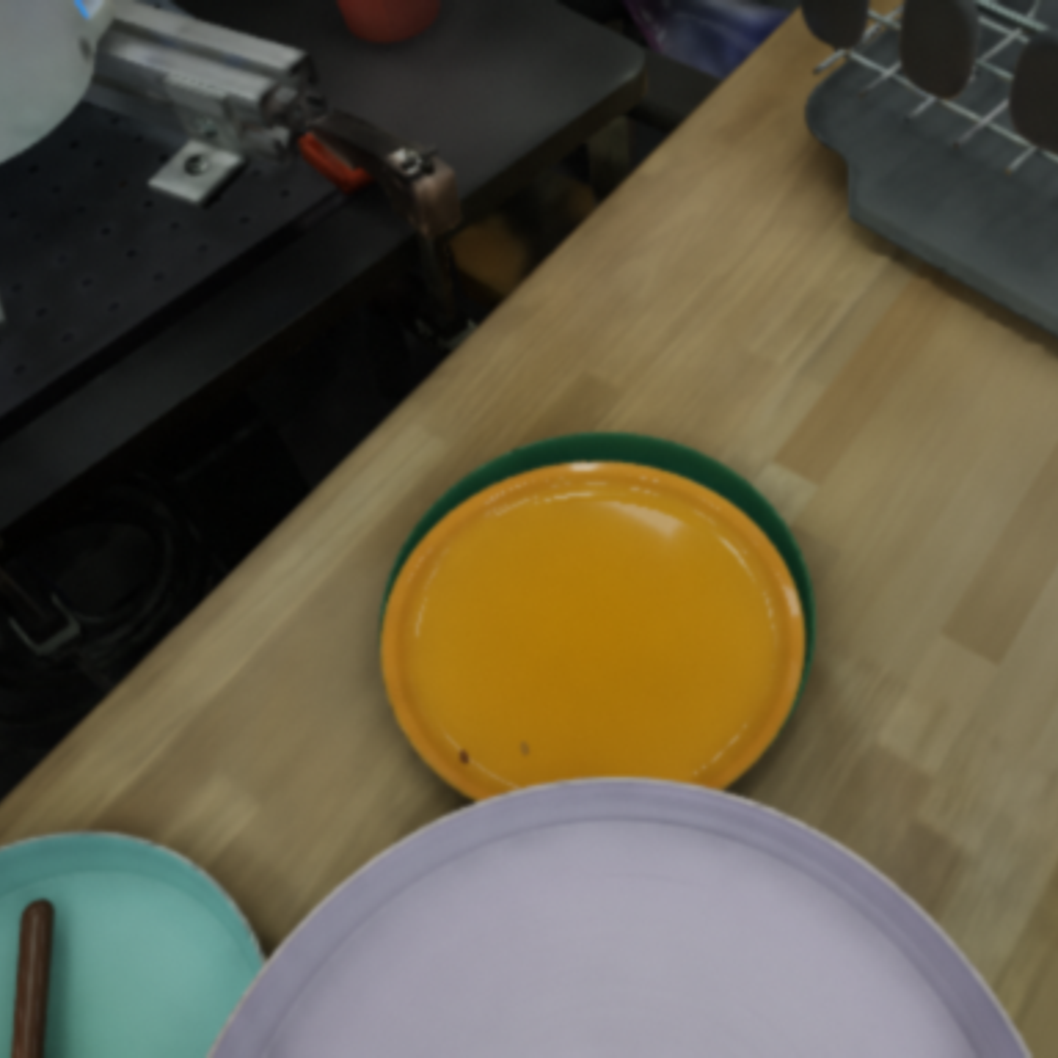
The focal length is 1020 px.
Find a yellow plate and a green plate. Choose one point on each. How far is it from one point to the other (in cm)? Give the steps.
Yellow plate: pixel (618, 560), depth: about 45.6 cm
Green plate: pixel (500, 469), depth: about 47.7 cm
Difference across the image: about 6.9 cm
Depth difference = 47.7 - 45.6 = 2.1 cm
Straight-line distance = sqrt(difference across the image^2 + depth difference^2) = sqrt(6.9^2 + 2.1^2) = 7.2 cm
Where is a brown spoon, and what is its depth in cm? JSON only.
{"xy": [31, 1034], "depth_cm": 36.6}
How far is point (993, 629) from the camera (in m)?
0.44
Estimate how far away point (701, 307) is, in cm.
54.3
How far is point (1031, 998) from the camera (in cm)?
36.4
